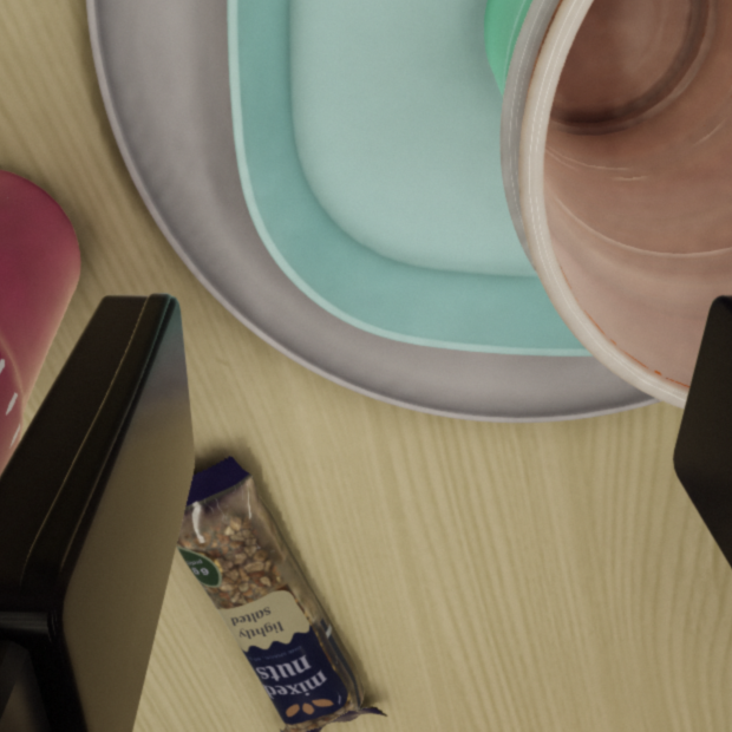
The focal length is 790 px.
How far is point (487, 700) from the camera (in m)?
0.362
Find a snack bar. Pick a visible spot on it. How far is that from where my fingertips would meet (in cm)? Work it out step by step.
Where the fingertips would meet: at (435, 358), depth ≈ 8.3 cm
Snack bar: at (268, 581), depth ≈ 31.1 cm
Forward = object depth - fingertip depth = 31.1 - 8.3 = 22.8 cm
Right of the fingertips ≈ -3.6 cm
Down from the fingertips ≈ 11.1 cm
Total distance = √(forward² + right² + down²) = √(22.8² + (-3.6)² + 11.1²) = 25.6 cm
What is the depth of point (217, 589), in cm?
31.0
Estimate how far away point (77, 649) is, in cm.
4.5
